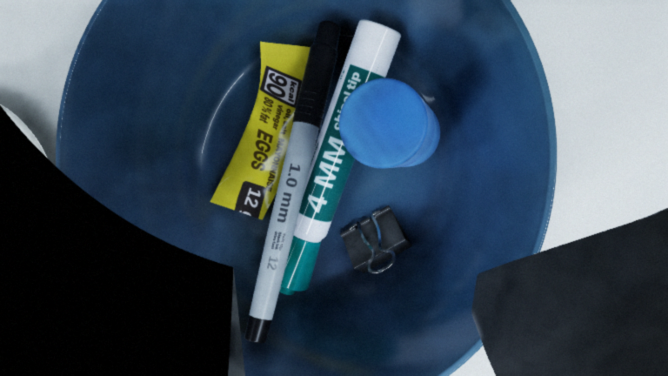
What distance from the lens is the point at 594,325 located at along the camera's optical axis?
0.066 m

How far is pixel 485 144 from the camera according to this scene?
0.607 ft

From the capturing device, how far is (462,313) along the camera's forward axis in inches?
6.56

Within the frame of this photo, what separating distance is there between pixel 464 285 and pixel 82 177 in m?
0.152

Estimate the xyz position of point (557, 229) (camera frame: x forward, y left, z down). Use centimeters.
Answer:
(20.5, -9.2, 1.7)

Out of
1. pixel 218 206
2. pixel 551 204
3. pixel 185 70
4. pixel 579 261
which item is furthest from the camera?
pixel 218 206

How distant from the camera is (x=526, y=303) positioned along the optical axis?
87 mm

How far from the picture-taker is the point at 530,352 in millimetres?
86

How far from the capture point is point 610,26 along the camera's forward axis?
7.72 inches

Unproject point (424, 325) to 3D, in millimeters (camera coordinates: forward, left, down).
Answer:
(179, -32, 49)

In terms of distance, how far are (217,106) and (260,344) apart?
0.110 meters

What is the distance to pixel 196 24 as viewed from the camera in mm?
207

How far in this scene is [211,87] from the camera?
9.14 inches

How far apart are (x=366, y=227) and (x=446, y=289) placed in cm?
4.9

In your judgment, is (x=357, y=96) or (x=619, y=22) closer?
(x=357, y=96)

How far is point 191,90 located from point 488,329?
17.1 cm

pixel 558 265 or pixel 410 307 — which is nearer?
pixel 558 265

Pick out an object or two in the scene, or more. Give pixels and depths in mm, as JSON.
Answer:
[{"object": "felt pen", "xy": [266, 279], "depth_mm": 198}, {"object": "blue cylinder", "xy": [375, 126], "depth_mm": 160}]
